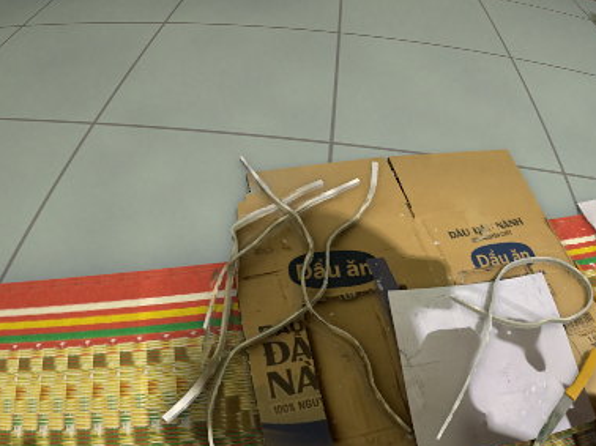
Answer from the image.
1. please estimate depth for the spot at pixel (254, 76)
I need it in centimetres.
Approximately 111.2 cm.
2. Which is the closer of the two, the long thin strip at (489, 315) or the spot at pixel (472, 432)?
That's the spot at pixel (472, 432).
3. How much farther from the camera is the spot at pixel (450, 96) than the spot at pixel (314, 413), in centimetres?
Around 51.7 cm, I think.
